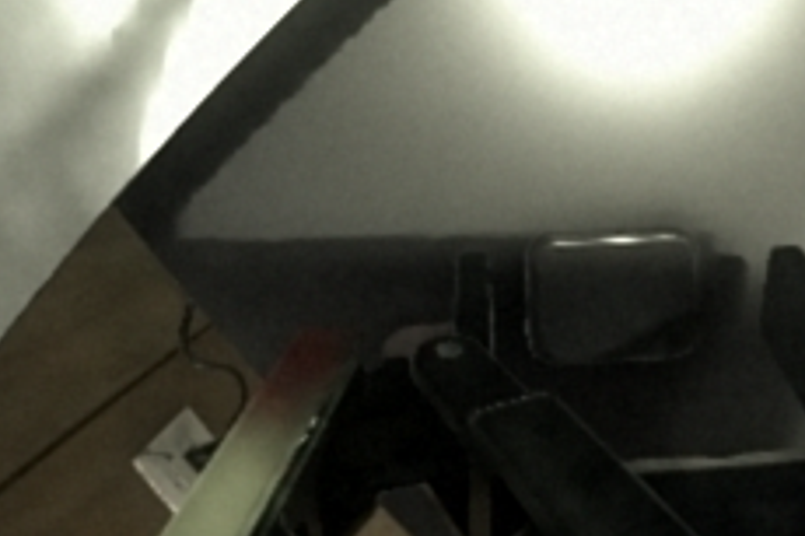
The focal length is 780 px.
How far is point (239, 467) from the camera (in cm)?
8.9
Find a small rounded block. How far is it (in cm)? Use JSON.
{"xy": [582, 306], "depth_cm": 17.9}
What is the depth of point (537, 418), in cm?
9.6
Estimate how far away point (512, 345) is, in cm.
19.0
